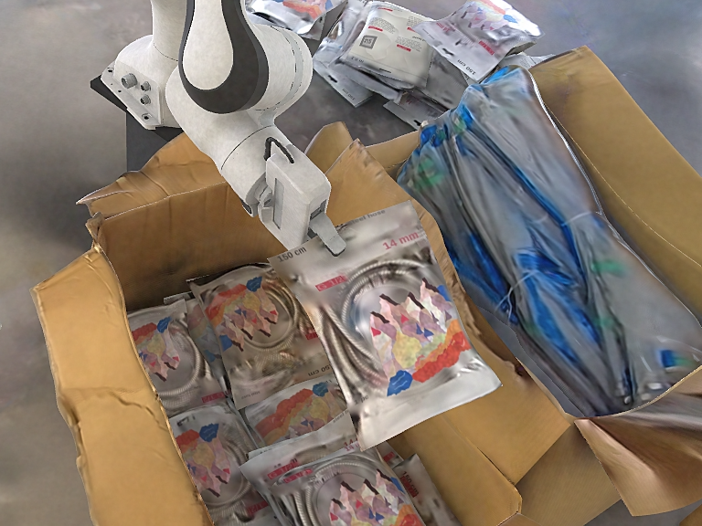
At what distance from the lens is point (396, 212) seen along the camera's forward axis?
1079 mm

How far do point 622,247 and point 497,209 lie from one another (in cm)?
21.5

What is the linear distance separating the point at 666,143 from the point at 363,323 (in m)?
0.832

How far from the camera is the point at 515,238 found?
1530mm

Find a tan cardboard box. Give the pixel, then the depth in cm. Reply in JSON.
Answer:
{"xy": [673, 197], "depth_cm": 152.4}

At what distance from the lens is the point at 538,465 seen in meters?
1.189

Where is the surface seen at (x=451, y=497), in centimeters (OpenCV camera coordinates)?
(14.5, 34.0, 131.6)

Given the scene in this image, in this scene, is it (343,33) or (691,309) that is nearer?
(691,309)

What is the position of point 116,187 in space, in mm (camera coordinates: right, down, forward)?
(-351, -113, 1359)

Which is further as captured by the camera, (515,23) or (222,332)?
(515,23)

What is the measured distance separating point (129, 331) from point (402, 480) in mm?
462

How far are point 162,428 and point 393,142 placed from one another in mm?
787

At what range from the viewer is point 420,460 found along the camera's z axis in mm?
1371

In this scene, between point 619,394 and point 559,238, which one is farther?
point 559,238

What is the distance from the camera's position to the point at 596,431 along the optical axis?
1.185 metres

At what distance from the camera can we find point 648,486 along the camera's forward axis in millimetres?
1173

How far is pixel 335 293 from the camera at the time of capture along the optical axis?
1027 millimetres

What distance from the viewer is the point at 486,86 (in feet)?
5.035
